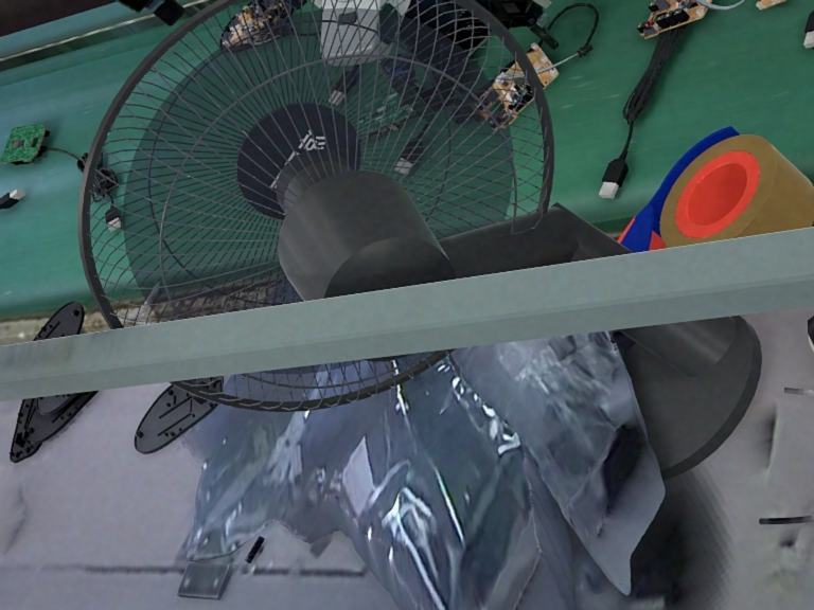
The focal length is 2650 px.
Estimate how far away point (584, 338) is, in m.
2.017
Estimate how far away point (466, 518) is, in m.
1.956
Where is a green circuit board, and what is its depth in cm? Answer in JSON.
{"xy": [39, 131], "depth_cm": 293.8}
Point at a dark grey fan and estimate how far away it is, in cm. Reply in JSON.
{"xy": [341, 107], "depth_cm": 180.9}
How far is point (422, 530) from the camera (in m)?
1.982
